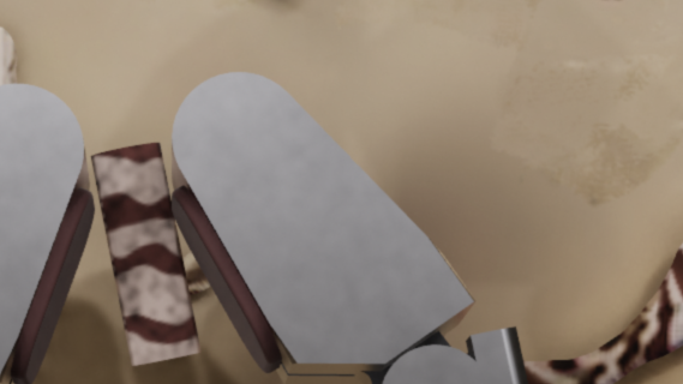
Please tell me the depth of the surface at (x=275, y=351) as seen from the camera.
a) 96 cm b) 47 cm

b

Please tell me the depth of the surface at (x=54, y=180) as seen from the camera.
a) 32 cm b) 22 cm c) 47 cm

c

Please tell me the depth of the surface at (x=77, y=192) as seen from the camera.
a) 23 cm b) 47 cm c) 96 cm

b

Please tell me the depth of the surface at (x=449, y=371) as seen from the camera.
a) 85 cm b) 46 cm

b

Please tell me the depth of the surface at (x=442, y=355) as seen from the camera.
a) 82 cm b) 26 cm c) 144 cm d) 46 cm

d

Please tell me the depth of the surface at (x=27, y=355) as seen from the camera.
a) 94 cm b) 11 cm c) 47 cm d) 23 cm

c

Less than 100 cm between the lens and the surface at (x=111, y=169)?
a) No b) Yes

b

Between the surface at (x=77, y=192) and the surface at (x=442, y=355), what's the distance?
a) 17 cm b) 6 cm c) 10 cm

b

